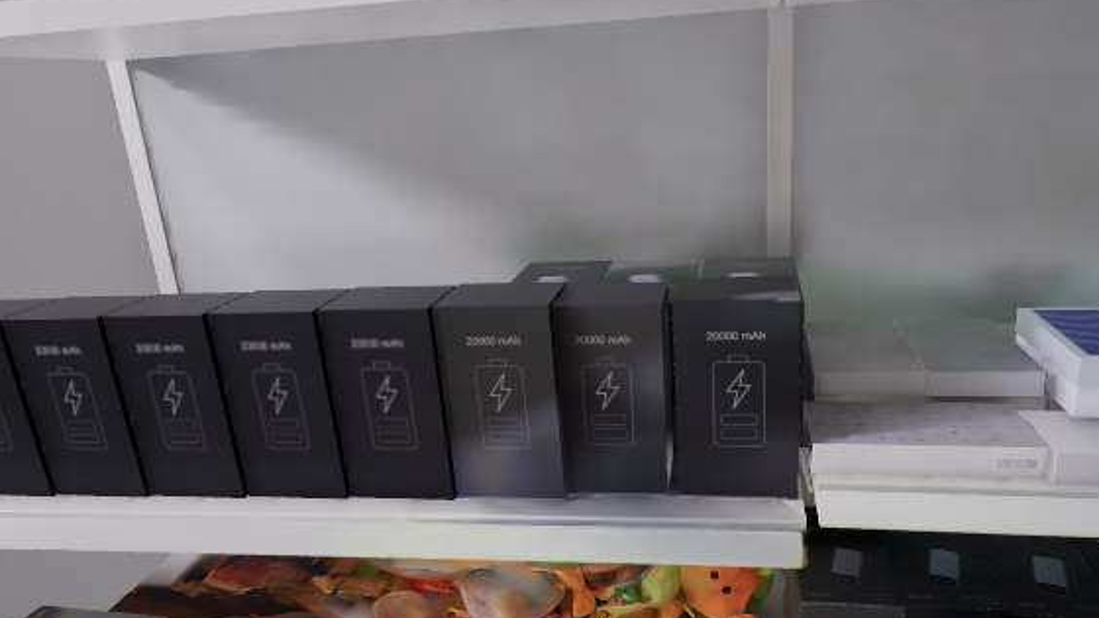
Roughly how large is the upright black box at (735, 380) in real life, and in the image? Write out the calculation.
Physical size ≈ 18.6 cm
Opposite edges: (735, 276), (735, 498)
Size in pixels = 498 − 276 = 222 px
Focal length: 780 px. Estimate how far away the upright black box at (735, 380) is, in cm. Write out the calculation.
Depth = focal length × physical size ÷ size in pixels = 780 × 18.6 ÷ 222 = 65.4 cm
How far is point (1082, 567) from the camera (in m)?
0.81
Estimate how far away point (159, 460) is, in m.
0.72
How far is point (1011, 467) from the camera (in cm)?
61.0
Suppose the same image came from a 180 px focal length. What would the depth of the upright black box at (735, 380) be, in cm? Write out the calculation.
Depth = focal length × physical size ÷ size in pixels = 180 × 18.6 ÷ 222 = 15.1 cm
